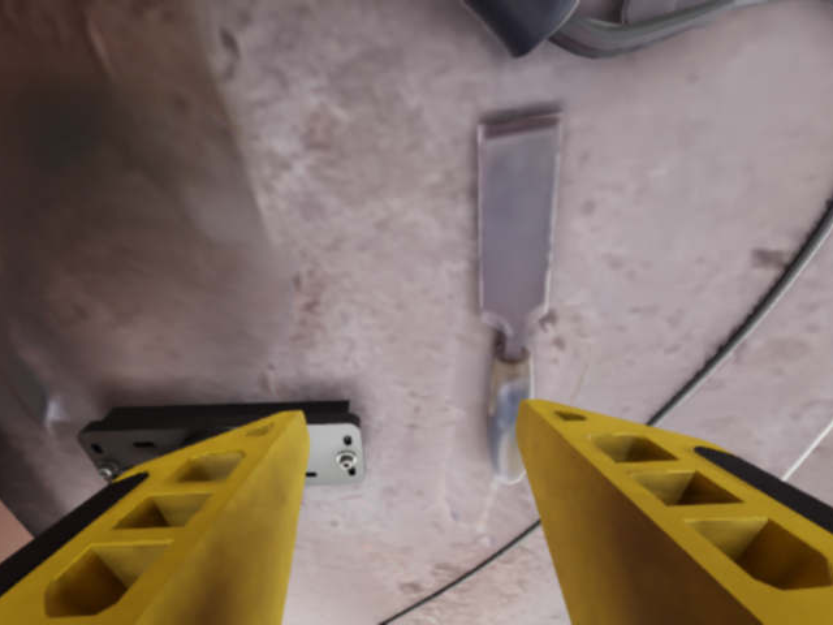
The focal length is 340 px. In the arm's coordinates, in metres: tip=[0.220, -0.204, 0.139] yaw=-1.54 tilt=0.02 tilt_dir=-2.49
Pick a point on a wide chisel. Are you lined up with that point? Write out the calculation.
Wide chisel: at (531, 172)
Where the gripper would land: (396, 253)
Gap right in the picture: about 0.070 m
Gap up in the picture: about 0.043 m
Picture right, in the arm's axes = (cos(yaw), sin(yaw)) = (cos(-1.54), sin(-1.54)) = (0.031, -1.000)
Picture up, in the arm's axes = (-sin(yaw), cos(yaw)) = (1.000, 0.031)
Move = gap right * picture right + gap up * picture up = 0.070 * (0.031, -1.000) + 0.043 * (1.000, 0.031) = (0.045, -0.069) m
Goal = tip + move = (0.220, -0.204) + (0.045, -0.069) = (0.265, -0.273) m
Length of the move = sqrt(0.045^2 + (-0.069)^2) = 0.082 m
Lined up (within 0.02 m)? 0.082 >= 0.02, so no
